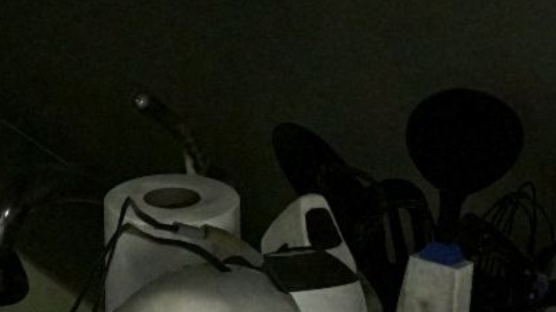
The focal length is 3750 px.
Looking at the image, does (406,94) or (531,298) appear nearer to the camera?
(531,298)

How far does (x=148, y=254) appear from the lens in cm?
254.8

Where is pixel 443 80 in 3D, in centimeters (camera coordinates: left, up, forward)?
(-12.5, 5.7, 283.3)

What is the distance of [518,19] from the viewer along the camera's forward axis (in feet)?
8.957

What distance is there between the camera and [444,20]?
9.235 ft

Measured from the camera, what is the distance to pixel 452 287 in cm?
236.0

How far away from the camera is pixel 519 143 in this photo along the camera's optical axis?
2.678 m

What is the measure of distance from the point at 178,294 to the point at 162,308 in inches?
0.51

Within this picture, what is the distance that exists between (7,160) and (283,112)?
45.0 cm

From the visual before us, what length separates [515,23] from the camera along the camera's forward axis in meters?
2.734

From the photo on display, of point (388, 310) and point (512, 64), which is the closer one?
point (388, 310)

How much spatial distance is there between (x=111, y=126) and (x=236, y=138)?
226mm

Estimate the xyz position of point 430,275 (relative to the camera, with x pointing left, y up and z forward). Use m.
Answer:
(-0.096, -0.075, 2.368)

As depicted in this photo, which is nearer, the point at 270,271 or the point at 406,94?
the point at 270,271

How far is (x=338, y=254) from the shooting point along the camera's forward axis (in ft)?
7.983

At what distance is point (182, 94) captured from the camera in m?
3.195

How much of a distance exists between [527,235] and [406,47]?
0.190m
